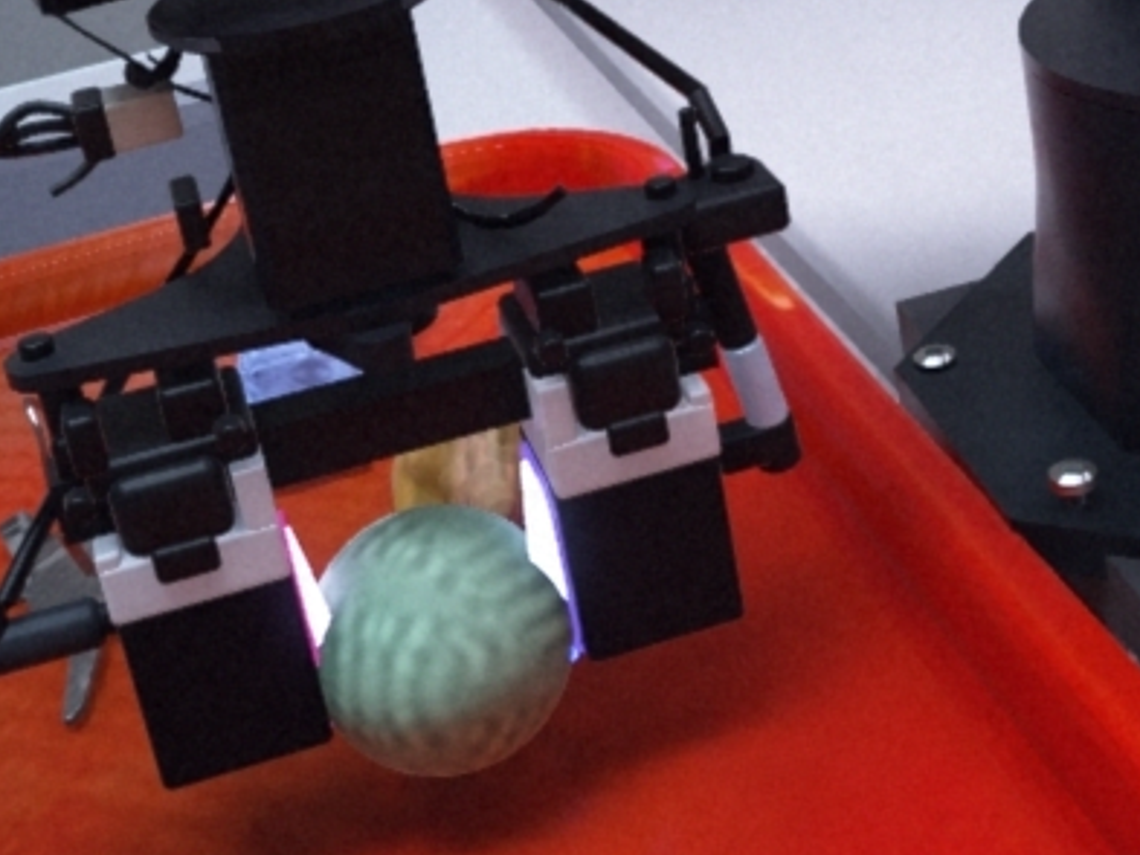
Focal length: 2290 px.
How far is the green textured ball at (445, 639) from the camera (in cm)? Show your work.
Real span: about 4.0 cm
Opposite edges: (445, 504), (445, 776)
Span in pixels = 776 - 504 = 272 px
Depth = focal length * real span / span in pixels = 2290 * 4.0 / 272 = 33.7 cm
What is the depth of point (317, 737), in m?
0.344
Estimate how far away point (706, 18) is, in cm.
71.9
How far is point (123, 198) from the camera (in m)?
0.757
